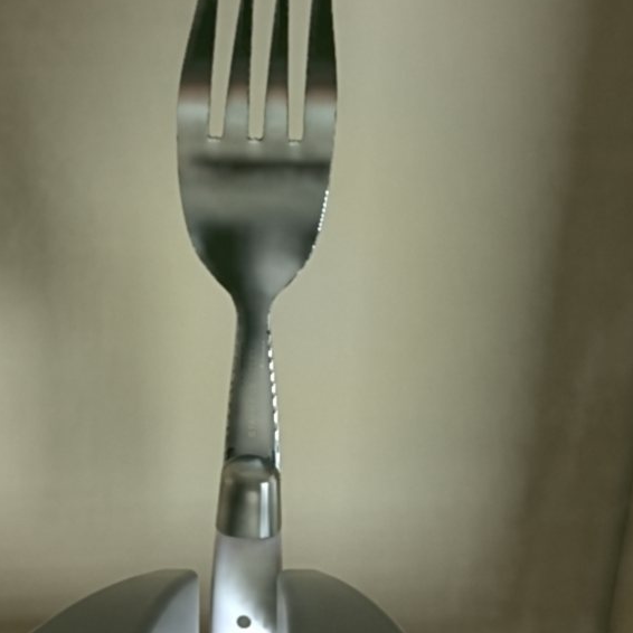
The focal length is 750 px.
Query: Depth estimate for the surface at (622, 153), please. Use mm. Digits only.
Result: 240
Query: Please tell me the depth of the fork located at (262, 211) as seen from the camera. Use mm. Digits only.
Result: 123
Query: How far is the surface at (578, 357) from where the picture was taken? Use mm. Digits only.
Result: 254
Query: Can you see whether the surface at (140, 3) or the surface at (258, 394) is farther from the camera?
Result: surface at (140, 3)
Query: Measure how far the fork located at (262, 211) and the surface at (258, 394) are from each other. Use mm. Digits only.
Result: 36
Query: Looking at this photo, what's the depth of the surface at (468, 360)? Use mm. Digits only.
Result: 251
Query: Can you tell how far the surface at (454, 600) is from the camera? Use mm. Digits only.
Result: 271
